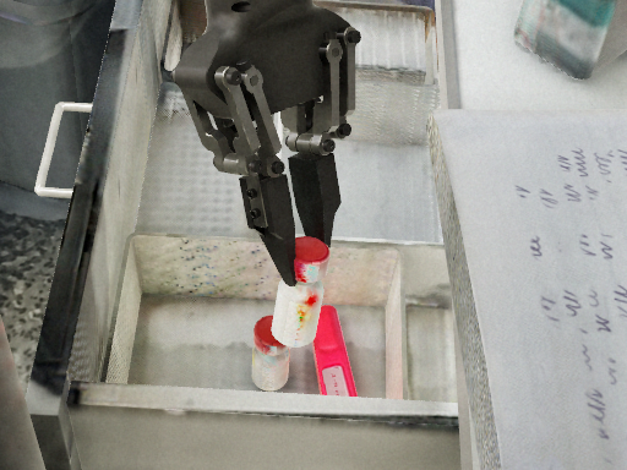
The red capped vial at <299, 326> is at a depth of 56.1 centimeters.
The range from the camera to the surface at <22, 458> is 44.5 centimeters.
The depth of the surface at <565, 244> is 35.9 centimeters.
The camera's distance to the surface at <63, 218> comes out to 154.2 centimeters.
